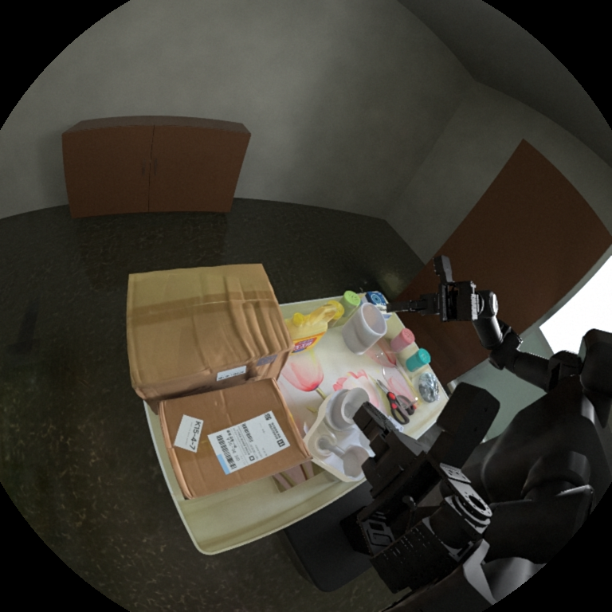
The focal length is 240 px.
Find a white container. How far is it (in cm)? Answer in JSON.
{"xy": [372, 322], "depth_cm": 80.2}
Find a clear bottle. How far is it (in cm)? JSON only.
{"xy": [404, 389], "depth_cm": 68.6}
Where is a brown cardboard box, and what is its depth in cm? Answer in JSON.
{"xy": [208, 427], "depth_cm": 35.6}
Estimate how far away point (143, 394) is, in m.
0.323
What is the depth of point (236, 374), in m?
0.432
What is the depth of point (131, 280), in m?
0.389
